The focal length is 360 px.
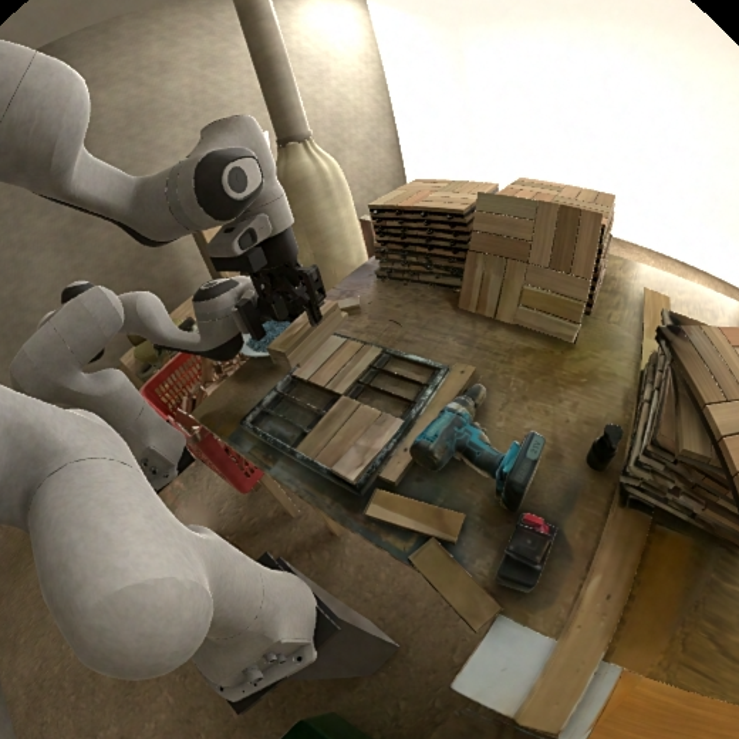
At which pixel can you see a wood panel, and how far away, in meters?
(552,284), 0.687 meters

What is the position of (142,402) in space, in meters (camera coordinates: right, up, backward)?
(-0.443, -0.057, -0.602)

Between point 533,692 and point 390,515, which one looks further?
point 390,515

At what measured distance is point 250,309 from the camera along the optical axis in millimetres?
681

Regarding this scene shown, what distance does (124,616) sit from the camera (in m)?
0.110

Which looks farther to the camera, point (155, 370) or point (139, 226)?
point (155, 370)

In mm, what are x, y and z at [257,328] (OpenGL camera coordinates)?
(-228, 86, -710)

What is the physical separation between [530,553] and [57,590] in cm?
47.1

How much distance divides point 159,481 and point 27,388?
334mm

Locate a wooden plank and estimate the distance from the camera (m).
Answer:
(567, 668), 0.279 m

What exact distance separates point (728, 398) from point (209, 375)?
1.401 m

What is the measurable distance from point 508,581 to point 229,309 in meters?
0.715

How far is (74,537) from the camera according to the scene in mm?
125

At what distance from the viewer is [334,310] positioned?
629mm

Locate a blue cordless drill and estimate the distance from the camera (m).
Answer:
(472, 445), 0.516 m

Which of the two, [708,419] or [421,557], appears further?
[421,557]

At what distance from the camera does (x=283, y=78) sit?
1550 mm

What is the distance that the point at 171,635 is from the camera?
123 mm

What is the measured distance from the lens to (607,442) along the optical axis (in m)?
0.446

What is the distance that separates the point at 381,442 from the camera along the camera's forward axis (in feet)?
1.927
